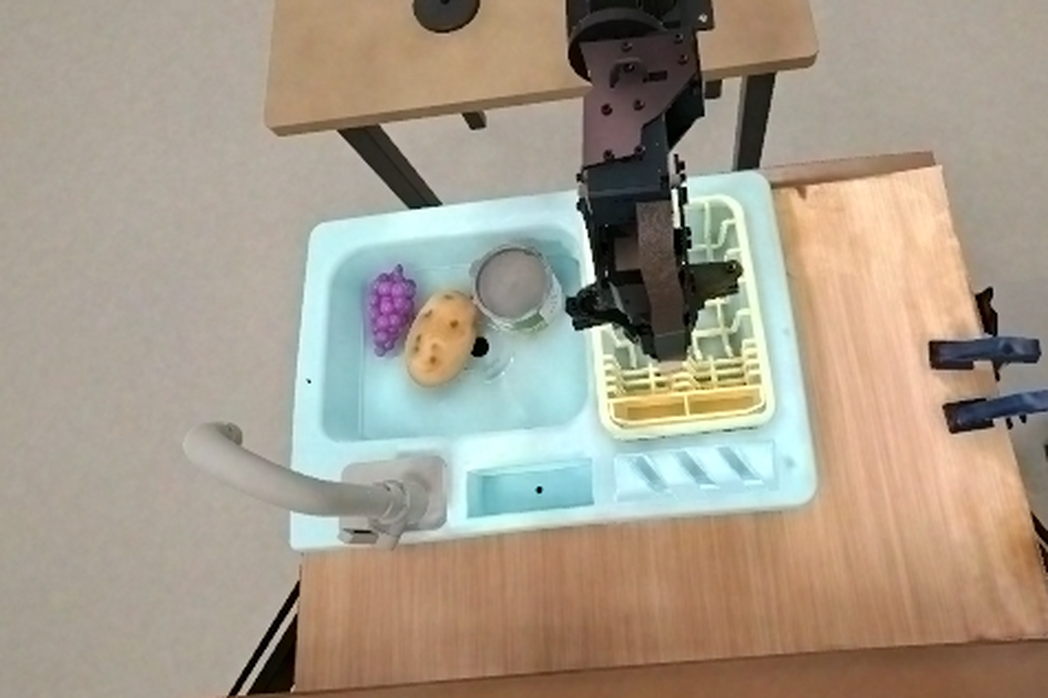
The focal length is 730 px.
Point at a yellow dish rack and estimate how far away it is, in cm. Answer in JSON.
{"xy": [690, 417], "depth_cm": 52.2}
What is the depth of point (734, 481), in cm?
49.7
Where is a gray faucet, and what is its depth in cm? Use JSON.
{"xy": [395, 496], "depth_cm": 46.8}
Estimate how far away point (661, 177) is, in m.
0.297
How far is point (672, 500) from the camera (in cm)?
51.0
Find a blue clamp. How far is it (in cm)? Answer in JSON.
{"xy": [958, 417], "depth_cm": 57.5}
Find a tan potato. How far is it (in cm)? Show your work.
Position in the image: (450, 315)
Edges: (420, 387), (461, 293)
Size in pixels = sqrt((461 - 420)^2 + (387 - 293)^2) = 103 px
Real size: about 8.3 cm
Distance from the camera = focal length * real size / size in pixels = 730 * 8.3 / 103 = 58.8 cm
